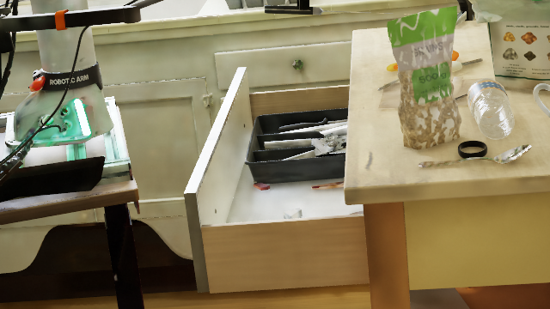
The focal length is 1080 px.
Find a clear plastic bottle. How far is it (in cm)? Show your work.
Position in the image: (492, 106)
Opposite edges: (471, 115), (509, 103)
Apparent size = sqrt((509 - 471)^2 + (115 - 103)^2) = 40 px
True size ≈ 6.6 cm
Depth = focal length * true size / apparent size = 1080 * 6.6 / 40 = 178.2 cm
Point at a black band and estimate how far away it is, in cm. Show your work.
Position in the image: (479, 145)
Opposite edges: (458, 150), (487, 147)
Apparent size = sqrt((487 - 458)^2 + (150 - 147)^2) = 29 px
True size ≈ 4.7 cm
Depth = focal length * true size / apparent size = 1080 * 4.7 / 29 = 175.0 cm
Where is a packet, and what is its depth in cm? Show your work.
Position in the image: (434, 85)
Opposite edges: (421, 12), (438, 144)
Apparent size = sqrt((438 - 421)^2 + (144 - 12)^2) = 133 px
True size ≈ 21.3 cm
Depth = focal length * true size / apparent size = 1080 * 21.3 / 133 = 173.0 cm
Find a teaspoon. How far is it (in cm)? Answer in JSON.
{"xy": [504, 157], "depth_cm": 162.8}
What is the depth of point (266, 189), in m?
2.150
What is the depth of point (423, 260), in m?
1.676
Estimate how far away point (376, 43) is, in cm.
242.3
